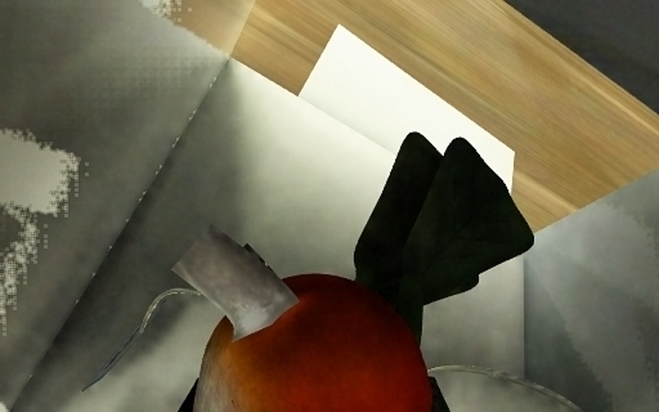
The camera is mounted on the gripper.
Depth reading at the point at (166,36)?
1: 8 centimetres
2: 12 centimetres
2: 12 centimetres
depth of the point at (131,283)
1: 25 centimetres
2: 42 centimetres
1: 25 centimetres
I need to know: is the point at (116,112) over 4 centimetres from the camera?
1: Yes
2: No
1: Yes
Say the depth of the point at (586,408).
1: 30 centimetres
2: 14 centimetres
1: 30 centimetres
